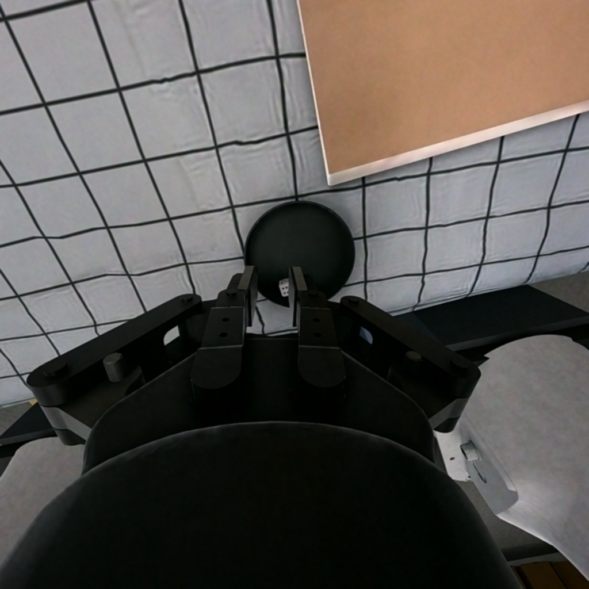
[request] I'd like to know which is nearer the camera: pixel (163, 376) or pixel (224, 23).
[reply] pixel (163, 376)
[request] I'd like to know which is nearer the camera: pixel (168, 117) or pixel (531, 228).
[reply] pixel (168, 117)
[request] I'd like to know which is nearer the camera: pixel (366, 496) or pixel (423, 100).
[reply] pixel (366, 496)
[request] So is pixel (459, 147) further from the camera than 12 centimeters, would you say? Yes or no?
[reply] yes
